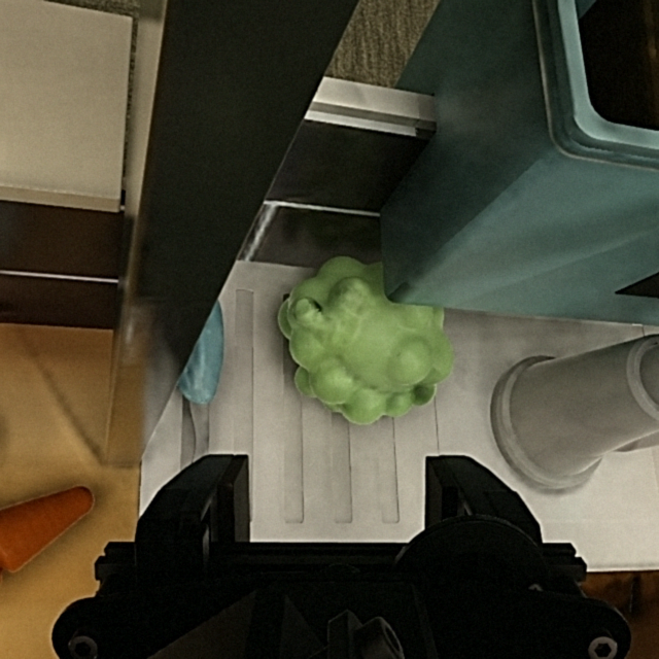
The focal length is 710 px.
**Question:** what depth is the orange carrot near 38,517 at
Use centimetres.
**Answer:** 20.2 cm

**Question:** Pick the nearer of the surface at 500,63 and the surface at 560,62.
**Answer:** The surface at 560,62

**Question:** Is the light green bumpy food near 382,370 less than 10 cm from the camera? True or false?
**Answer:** False

